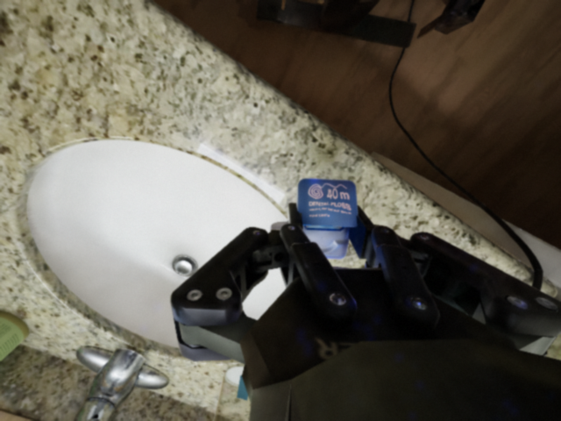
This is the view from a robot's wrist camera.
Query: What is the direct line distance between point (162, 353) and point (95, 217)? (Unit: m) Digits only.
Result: 0.261
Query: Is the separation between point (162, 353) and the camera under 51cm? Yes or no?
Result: Yes.
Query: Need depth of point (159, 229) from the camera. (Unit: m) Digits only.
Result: 0.465
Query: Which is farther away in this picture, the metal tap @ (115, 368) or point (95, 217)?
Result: point (95, 217)
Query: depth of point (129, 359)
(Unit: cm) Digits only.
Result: 30.4
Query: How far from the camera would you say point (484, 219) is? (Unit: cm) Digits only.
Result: 45.3
